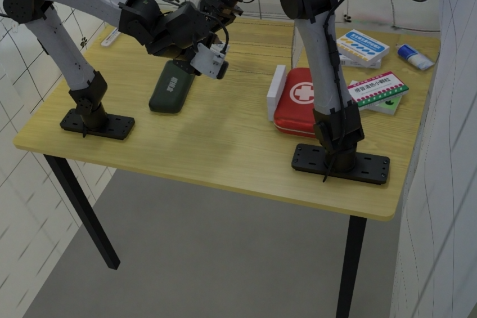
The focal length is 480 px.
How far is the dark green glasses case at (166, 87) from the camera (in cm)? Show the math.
True size ≈ 9.0 cm
Edge pixels: (156, 83), (186, 96)
Size in the image = √((186 - 156)² + (96 - 83)²) = 33 px
Distance = focal length × true size / size in the image = 480 × 9.0 / 33 = 130.9 cm
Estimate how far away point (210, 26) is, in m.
1.14
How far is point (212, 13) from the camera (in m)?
1.12
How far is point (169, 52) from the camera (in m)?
1.00
